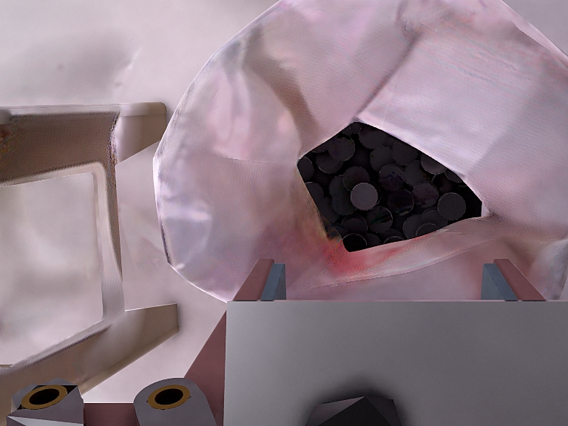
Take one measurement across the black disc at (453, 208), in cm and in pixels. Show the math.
Real size: about 3.5 cm
Edge pixels: (441, 196), (462, 216)
Apparent size = sqrt((462 - 441)^2 + (216 - 196)^2) = 29 px
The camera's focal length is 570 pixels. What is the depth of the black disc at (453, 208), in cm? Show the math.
Depth = focal length * real size / apparent size = 570 * 3.5 / 29 = 68.8 cm
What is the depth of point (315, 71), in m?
0.416
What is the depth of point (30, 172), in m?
0.527
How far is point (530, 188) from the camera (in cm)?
43.5
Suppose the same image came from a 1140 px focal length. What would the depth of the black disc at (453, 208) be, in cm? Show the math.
Depth = focal length * real size / apparent size = 1140 * 3.5 / 29 = 137.6 cm
